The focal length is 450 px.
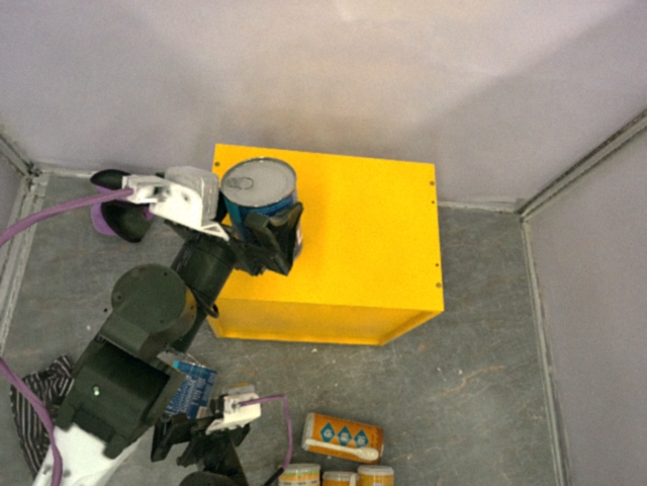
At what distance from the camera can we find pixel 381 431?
33.85 inches

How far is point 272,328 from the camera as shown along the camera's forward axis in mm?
880

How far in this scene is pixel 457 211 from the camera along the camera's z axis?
1.115 m

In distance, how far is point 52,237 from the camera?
0.957 m

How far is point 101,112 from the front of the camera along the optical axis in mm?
857

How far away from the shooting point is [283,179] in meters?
0.517

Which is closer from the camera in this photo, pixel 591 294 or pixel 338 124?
pixel 338 124

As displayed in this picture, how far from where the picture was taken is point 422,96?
0.789m

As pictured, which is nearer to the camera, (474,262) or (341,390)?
(341,390)

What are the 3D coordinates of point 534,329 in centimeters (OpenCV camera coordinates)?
(48.5, 19.9, 103.3)

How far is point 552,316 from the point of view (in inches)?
42.00

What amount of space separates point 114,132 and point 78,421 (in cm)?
68.5

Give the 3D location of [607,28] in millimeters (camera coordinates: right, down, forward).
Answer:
(406, -306, 644)

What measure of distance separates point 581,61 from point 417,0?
0.978ft

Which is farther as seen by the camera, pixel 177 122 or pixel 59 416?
pixel 177 122

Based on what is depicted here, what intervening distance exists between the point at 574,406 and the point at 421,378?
341 mm

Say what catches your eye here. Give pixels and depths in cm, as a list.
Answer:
- orange canister [357,439]: 83.7 cm

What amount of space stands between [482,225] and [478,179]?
4.74 inches
